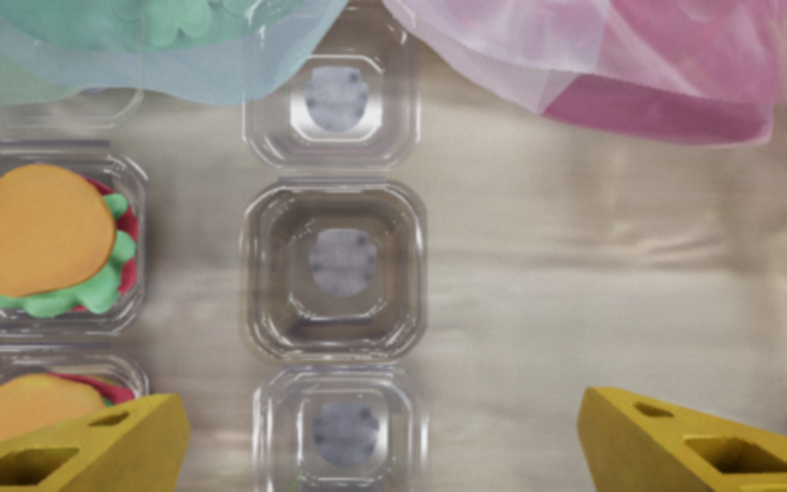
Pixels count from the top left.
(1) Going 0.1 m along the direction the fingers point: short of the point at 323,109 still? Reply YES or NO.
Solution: YES
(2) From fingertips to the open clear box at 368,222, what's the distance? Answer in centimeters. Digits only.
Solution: 12.7
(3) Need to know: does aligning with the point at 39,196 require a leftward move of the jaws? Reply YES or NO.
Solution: YES
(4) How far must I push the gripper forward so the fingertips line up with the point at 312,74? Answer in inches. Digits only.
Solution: 6.6
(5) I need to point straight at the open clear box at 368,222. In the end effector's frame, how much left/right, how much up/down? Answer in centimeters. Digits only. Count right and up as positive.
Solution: [-0.7, -1.3]
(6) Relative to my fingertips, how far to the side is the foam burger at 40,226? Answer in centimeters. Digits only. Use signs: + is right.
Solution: -13.8
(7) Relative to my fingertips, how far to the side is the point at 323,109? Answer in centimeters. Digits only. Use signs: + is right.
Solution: -2.9
